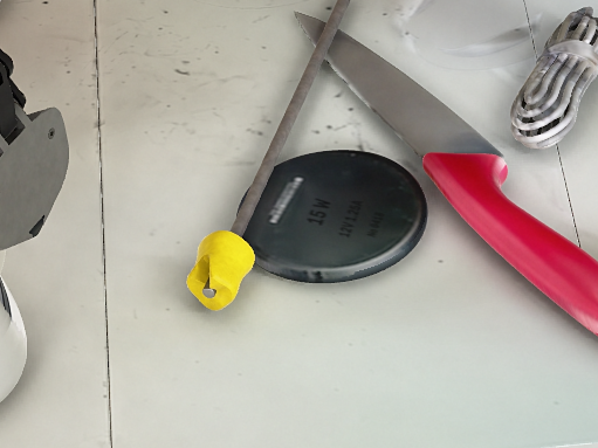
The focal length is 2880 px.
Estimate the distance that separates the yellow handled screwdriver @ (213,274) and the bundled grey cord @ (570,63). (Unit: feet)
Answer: 0.7
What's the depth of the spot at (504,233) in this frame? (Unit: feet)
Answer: 4.1
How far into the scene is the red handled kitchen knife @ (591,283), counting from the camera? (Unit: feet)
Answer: 4.0
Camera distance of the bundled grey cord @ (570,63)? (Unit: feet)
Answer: 4.4
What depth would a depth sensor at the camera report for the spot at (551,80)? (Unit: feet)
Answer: 4.4
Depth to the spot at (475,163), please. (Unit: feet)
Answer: 4.3
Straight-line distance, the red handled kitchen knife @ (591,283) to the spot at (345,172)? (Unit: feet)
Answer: 0.5
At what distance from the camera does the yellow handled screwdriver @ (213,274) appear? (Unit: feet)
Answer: 4.1
